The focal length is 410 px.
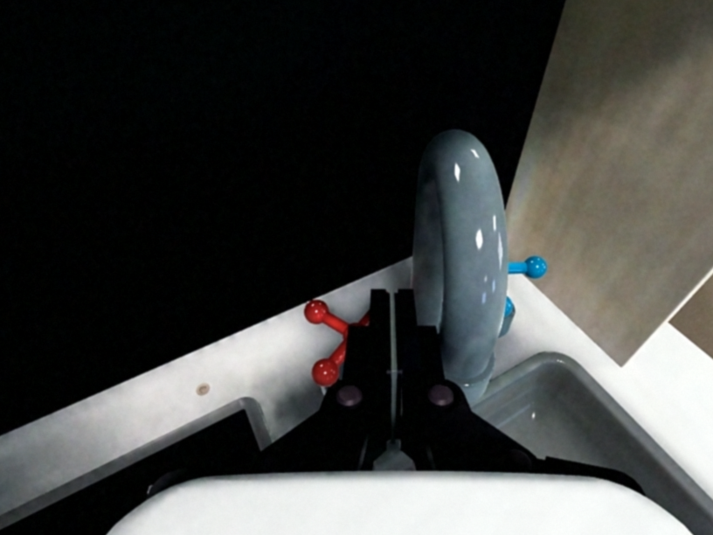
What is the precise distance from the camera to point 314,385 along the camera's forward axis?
25.1 centimetres

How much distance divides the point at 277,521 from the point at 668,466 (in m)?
0.233

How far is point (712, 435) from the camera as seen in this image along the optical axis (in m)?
0.215

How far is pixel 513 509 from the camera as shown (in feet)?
0.209

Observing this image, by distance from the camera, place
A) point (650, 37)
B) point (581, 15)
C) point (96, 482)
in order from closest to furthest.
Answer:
point (650, 37), point (581, 15), point (96, 482)

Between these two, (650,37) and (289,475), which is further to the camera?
(650,37)

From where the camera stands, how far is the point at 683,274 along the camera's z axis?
0.187 meters

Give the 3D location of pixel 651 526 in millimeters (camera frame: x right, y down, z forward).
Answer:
(47, 41, 62)

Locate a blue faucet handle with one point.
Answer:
(537, 269)

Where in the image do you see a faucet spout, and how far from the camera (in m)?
[456, 191], 0.107 m

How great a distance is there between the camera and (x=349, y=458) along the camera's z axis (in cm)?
8.5

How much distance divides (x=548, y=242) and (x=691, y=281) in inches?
3.41

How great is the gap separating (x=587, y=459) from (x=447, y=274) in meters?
0.224

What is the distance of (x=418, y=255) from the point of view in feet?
0.597

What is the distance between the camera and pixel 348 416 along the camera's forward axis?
0.310 ft

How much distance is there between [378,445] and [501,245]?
2.40 inches

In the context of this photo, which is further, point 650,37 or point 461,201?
point 650,37

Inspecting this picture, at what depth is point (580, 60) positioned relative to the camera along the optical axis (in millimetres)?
196

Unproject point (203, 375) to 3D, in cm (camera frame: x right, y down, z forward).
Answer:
(-9.4, 6.7, 26.0)
